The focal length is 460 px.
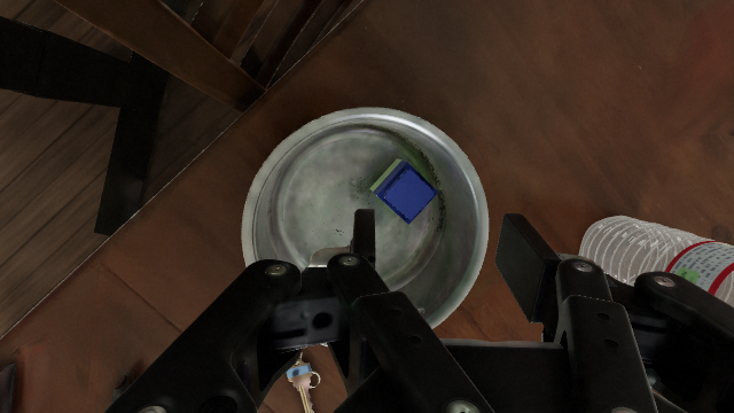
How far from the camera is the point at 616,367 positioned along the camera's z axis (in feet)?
0.266

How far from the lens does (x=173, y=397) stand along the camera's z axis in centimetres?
7.6

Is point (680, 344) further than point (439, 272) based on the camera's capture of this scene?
No

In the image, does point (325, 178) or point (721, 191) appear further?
point (721, 191)

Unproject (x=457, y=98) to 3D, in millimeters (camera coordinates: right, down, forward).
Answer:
(70, -85, 358)

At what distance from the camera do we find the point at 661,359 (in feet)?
0.394

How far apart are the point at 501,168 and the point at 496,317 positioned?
0.128m

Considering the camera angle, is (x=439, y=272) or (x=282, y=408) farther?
(x=282, y=408)

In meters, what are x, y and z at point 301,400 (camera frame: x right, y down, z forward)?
(-0.055, 0.162, 0.382)

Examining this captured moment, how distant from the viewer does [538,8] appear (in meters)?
0.355

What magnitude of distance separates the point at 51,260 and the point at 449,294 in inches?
43.06

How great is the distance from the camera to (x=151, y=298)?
13.86 inches

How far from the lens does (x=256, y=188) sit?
270mm

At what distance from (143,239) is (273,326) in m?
0.272

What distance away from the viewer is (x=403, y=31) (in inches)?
13.55

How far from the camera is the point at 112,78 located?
2.532 ft

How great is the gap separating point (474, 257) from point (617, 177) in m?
0.177
